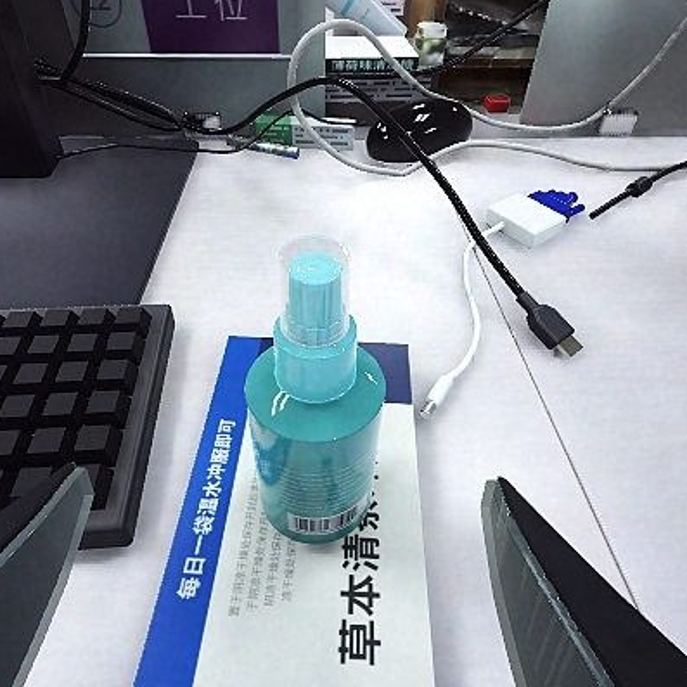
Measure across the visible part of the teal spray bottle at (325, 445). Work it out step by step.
Actual size ≈ 4.3 cm
Opposite edges: (252, 445), (378, 445)
Size in pixels = 378 - 252 = 126 px
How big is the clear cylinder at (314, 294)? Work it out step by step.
Actual size ≈ 3.1 cm
Opposite edges: (314, 235), (314, 347)
Size in pixels = 347 - 235 = 112 px
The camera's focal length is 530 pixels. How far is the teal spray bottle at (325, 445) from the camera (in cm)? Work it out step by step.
Distance = focal length * actual size / size in pixels = 530 * 4.3 / 126 = 18.1 cm
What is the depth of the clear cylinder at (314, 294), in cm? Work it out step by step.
Distance = focal length * actual size / size in pixels = 530 * 3.1 / 112 = 14.7 cm
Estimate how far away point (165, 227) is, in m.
0.393
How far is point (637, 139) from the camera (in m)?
0.547
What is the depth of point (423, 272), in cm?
37.3
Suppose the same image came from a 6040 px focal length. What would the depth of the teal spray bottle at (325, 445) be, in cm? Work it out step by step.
Distance = focal length * actual size / size in pixels = 6040 * 4.3 / 126 = 206.1 cm
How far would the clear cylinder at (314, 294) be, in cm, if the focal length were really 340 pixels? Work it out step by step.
Distance = focal length * actual size / size in pixels = 340 * 3.1 / 112 = 9.4 cm
